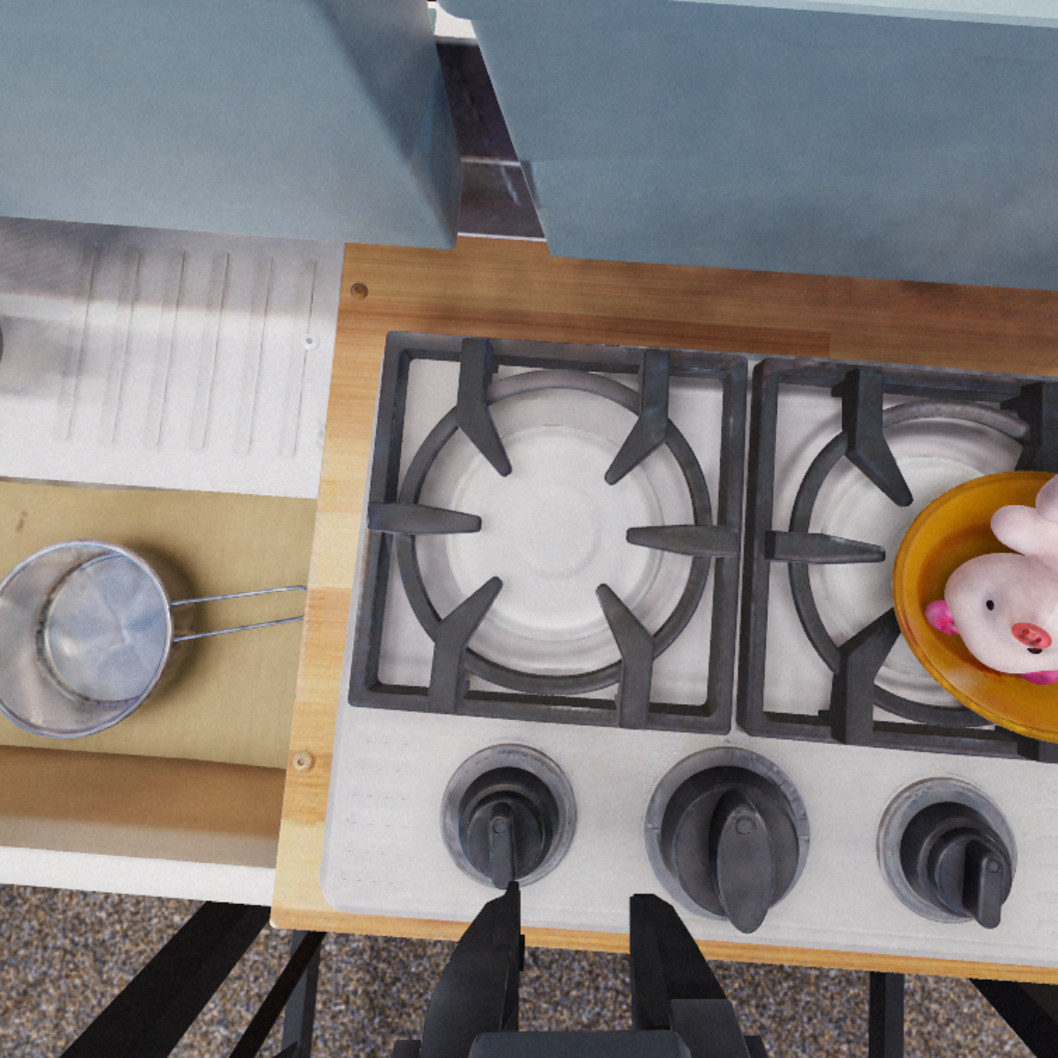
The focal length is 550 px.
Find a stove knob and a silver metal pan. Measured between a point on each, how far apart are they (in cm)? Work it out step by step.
Stove knob: at (504, 844), depth ≈ 17.9 cm
Silver metal pan: at (131, 613), depth ≈ 30.7 cm
Difference in the image plane ≈ 22.6 cm
Depth difference = 30.7 − 17.9 = 12.8 cm
Straight-line distance = √(difference in the image plane² + depth difference²) = √(22.6² + 12.8²) = 26.0 cm
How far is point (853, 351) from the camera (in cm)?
22.8
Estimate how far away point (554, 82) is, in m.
0.085
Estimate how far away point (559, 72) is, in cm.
8.2
